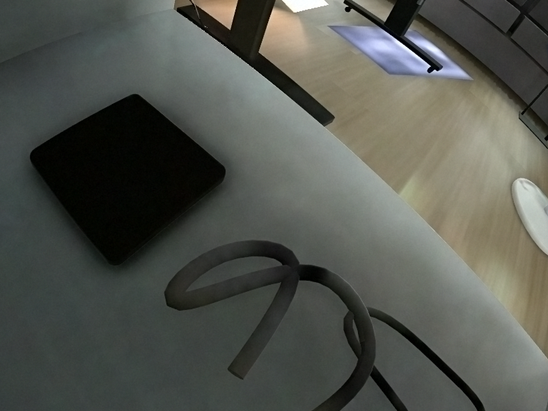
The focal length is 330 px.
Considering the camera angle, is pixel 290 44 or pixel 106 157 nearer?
pixel 106 157

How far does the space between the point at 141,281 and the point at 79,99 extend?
0.463 feet

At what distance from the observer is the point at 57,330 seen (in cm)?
12.2

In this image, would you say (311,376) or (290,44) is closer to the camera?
(311,376)

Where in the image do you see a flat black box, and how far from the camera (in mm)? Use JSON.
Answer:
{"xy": [99, 182], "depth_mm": 157}

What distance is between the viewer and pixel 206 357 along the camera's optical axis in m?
0.139

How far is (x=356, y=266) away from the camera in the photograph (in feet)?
0.629

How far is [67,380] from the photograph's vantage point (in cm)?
11.2

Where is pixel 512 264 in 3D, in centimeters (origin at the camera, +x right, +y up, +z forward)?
(75.4, -18.9, 84.3)

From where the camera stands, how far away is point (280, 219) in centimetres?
19.4

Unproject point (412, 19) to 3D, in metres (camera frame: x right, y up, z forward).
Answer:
(0.668, 0.897, 1.319)

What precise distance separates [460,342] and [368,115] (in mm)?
914

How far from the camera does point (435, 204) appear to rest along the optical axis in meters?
0.863

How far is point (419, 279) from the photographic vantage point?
20.0 cm

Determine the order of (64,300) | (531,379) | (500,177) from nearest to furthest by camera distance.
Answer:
(64,300), (531,379), (500,177)

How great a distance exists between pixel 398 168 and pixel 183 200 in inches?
33.00

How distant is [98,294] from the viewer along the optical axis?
138 mm

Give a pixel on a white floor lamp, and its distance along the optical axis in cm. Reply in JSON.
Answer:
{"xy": [530, 196], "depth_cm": 104.9}

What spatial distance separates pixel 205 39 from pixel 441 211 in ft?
2.647
